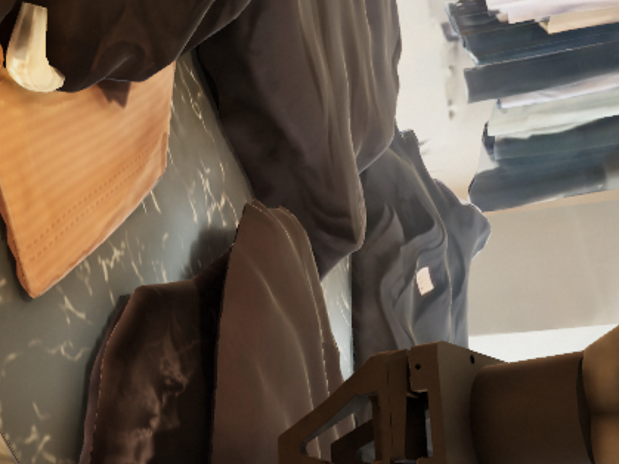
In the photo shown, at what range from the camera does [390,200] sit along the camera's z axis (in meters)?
1.128

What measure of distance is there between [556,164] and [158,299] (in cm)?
147.5

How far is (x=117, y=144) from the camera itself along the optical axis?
0.489 meters

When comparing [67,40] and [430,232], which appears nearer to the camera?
[67,40]

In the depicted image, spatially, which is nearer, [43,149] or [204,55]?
[43,149]

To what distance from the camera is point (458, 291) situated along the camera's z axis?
128.8 centimetres

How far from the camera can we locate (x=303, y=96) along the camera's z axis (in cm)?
71.2

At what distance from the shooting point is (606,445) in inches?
14.64

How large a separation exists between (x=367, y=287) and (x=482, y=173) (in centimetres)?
90.9

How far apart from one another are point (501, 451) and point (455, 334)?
2.915 feet

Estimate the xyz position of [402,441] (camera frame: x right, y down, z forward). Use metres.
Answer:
(0.038, 0.085, 0.396)

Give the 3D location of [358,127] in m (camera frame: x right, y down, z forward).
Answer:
(0.045, -0.097, 0.917)

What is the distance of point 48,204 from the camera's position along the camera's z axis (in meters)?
0.423

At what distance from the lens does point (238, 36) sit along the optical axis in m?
0.650

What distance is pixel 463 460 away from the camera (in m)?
0.386

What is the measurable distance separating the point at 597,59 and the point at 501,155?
0.255 metres

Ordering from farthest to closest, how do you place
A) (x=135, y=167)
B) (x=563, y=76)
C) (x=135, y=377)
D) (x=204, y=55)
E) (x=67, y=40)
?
(x=563, y=76) > (x=204, y=55) > (x=135, y=167) > (x=135, y=377) > (x=67, y=40)
